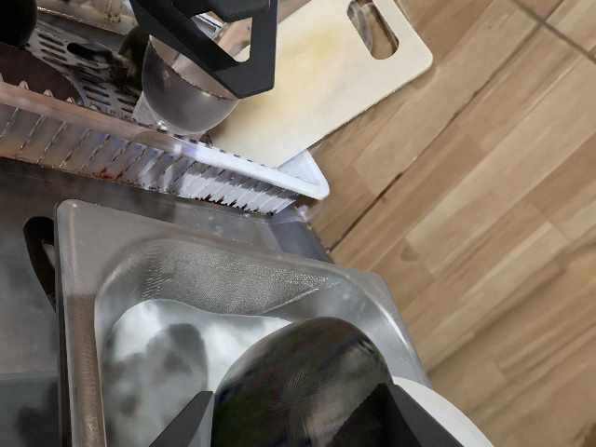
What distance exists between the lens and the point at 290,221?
0.668m

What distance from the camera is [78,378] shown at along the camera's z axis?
206 millimetres

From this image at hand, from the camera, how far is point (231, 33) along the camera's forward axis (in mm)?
758

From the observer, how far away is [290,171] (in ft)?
2.140

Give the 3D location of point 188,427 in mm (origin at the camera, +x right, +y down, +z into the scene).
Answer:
(-18, 34, 86)

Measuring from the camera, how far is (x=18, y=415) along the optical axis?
0.349 m

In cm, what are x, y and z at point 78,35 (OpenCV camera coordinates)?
(-28.8, -24.6, 67.3)

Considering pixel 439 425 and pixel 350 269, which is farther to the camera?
pixel 350 269

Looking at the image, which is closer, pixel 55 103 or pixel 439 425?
pixel 439 425

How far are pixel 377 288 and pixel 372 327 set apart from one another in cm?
3.3

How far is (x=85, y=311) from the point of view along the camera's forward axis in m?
0.226

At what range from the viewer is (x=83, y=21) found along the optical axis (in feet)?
2.130

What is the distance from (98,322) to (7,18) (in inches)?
15.94

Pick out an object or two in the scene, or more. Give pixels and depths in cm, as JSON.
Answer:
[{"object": "white dish rack", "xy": [114, 157], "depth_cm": 46.6}, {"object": "steel tray", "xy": [62, 373], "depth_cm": 21.0}]

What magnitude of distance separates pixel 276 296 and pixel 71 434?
0.679 ft

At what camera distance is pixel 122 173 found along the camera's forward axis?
48.8 cm

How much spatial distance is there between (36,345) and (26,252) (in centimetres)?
8.6

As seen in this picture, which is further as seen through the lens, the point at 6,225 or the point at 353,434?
the point at 6,225
